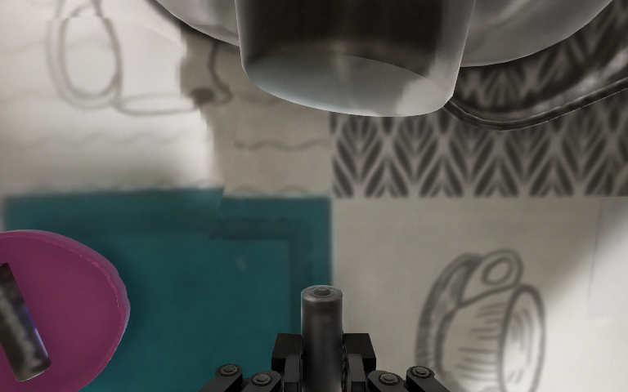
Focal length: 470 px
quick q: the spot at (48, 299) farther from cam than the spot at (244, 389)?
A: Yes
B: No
A
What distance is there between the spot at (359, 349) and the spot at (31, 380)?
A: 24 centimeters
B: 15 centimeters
B
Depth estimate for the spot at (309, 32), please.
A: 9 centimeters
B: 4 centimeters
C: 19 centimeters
A
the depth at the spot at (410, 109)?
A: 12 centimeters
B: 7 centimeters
A
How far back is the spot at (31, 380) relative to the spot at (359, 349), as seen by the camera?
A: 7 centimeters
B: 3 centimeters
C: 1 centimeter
A
